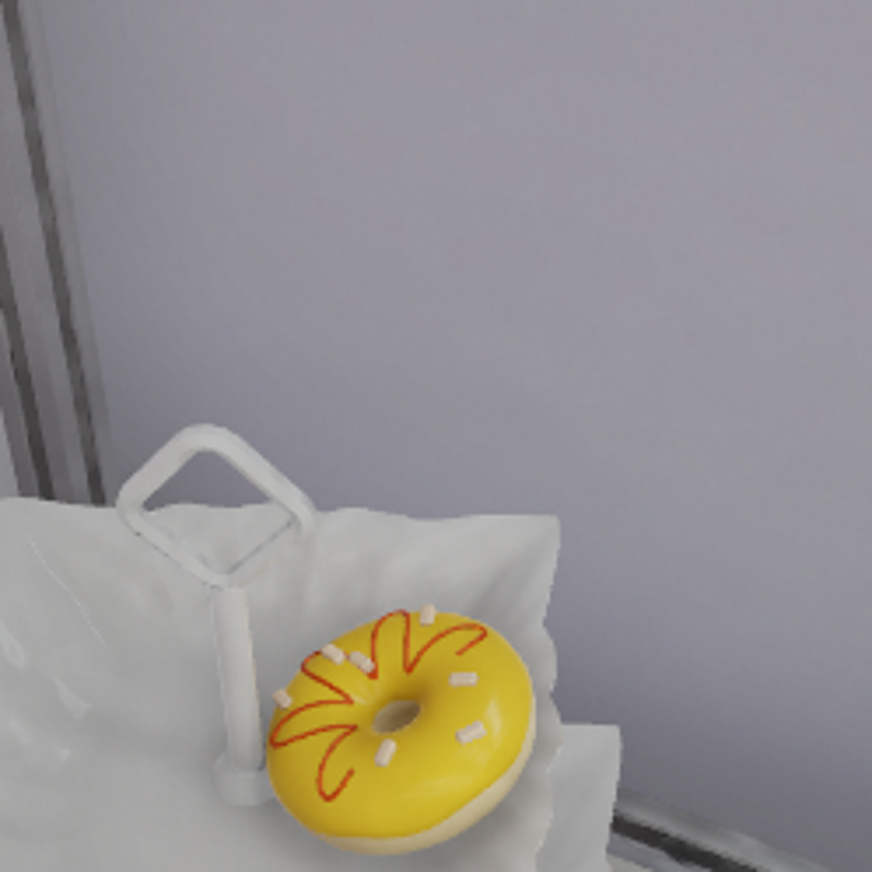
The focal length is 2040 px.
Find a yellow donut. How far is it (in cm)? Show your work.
Pixel: (400, 782)
Edges: (304, 827), (498, 634)
Size in the image = sqrt((498 - 304)**2 + (827 - 634)**2) = 274 px
Real size ~ 6.5 cm
Distance from the camera = focal length * real size / size in the image = 2040 * 6.5 / 274 = 48.4 cm
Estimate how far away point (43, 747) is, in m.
0.508
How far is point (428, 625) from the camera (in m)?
0.506
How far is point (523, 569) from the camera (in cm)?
54.4
